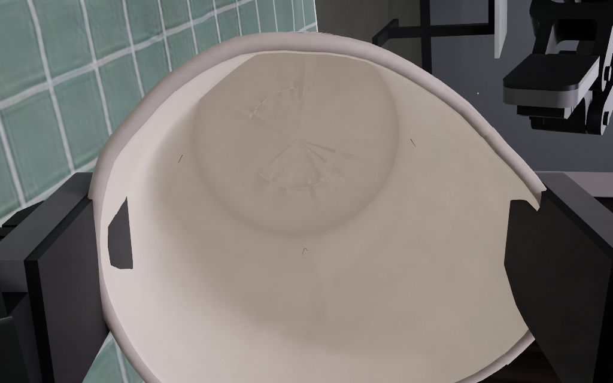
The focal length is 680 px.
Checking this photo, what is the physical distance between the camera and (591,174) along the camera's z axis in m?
1.119

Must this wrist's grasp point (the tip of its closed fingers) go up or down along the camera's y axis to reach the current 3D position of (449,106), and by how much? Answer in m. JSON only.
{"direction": "up", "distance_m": 0.019}

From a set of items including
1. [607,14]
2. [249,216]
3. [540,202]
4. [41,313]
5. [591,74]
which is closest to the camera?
[41,313]

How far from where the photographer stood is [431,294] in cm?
13.3

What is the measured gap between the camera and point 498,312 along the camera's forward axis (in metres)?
0.115

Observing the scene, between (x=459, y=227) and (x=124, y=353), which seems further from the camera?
(x=459, y=227)

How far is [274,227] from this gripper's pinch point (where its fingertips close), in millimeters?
66

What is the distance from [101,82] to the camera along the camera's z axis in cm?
36.5

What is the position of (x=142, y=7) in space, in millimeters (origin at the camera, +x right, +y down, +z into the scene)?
(-96, -108, 399)

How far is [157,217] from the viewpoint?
0.469ft

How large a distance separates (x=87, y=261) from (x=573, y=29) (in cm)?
20.5

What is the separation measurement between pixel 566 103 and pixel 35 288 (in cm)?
16.3

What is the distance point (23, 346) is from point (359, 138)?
0.364ft

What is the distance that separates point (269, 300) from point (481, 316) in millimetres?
48

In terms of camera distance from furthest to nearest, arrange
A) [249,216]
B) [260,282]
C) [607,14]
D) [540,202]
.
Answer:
[607,14] → [249,216] → [260,282] → [540,202]

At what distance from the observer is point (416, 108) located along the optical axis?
0.505ft

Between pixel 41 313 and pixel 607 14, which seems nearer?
pixel 41 313

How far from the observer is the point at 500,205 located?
0.120m

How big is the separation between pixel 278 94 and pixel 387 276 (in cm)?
5.3

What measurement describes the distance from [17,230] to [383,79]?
10.5 centimetres

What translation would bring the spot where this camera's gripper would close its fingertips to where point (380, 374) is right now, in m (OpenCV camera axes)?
(0.011, 0.026, 0.007)

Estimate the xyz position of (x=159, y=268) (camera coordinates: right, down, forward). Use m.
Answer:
(-0.028, 0.015, 0.132)

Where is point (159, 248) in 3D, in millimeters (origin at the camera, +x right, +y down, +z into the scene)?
(-30, 12, 137)

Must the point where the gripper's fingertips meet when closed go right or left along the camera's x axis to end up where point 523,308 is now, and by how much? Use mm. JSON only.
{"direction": "right", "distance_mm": 32}

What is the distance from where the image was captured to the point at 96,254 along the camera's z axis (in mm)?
98

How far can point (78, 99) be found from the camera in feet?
1.140
